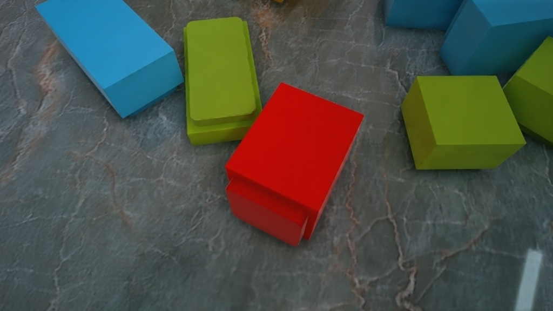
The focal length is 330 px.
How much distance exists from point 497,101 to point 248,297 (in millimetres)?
115

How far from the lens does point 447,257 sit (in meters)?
0.120

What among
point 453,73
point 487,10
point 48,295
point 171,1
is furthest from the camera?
point 171,1

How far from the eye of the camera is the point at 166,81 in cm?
14.4

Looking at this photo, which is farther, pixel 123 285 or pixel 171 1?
pixel 171 1

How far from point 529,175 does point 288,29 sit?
0.426 feet

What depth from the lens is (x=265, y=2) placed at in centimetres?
18.9

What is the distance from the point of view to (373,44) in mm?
173

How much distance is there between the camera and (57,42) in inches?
6.75

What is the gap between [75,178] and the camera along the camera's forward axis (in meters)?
0.134

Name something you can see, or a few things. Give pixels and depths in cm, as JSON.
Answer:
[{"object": "small green toy brick", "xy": [487, 130], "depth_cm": 11.8}, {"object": "blue toy brick", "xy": [111, 31], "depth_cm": 14.1}, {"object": "red toy brick", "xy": [274, 173], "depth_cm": 10.1}]

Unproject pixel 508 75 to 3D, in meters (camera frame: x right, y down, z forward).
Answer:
(0.114, -0.039, 0.163)

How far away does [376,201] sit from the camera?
13.0 centimetres

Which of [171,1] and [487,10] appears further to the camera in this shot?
[171,1]

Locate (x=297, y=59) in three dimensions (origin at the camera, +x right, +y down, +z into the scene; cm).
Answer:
(1.0, -4.8, 16.7)

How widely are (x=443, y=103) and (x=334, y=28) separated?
80 mm

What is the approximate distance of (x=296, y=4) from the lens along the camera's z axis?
0.616 feet

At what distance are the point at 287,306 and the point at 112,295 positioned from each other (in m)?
0.059
